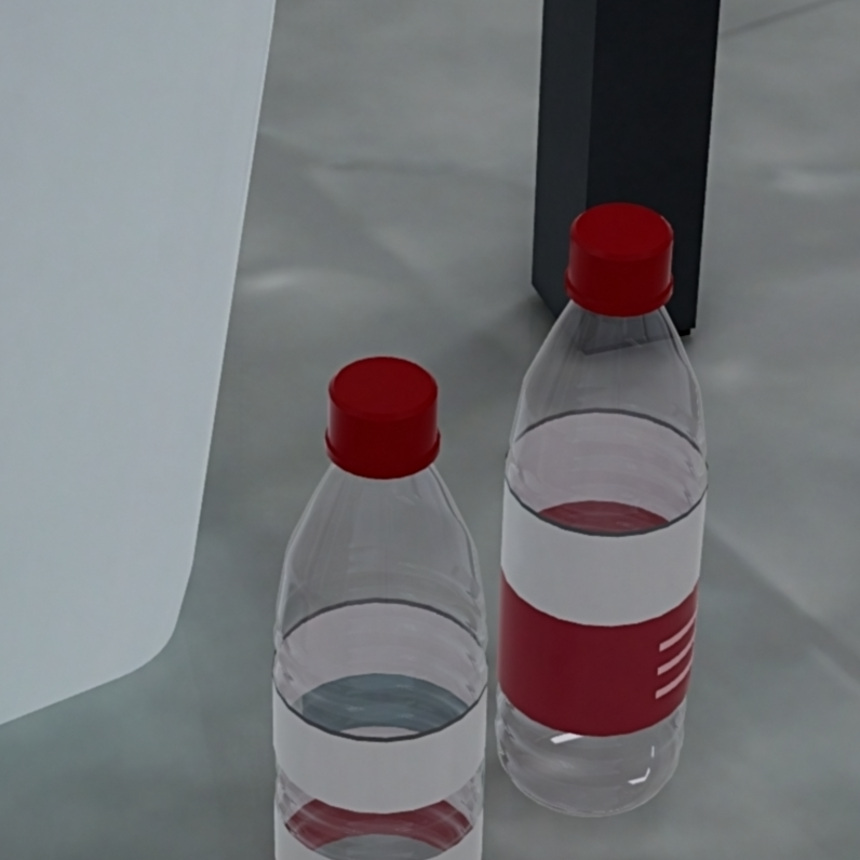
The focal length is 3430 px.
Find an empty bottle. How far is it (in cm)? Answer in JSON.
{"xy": [364, 536], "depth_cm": 97.4}
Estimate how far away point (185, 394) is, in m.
1.109
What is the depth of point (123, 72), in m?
0.990
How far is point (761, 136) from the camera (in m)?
1.502
